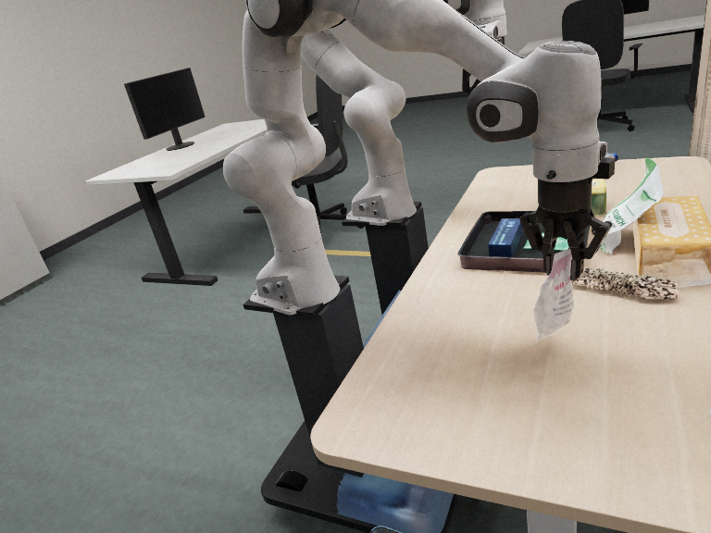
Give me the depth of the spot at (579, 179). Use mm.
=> 716 millimeters
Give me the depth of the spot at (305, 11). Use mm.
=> 804 millimeters
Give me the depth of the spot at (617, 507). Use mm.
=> 620 millimeters
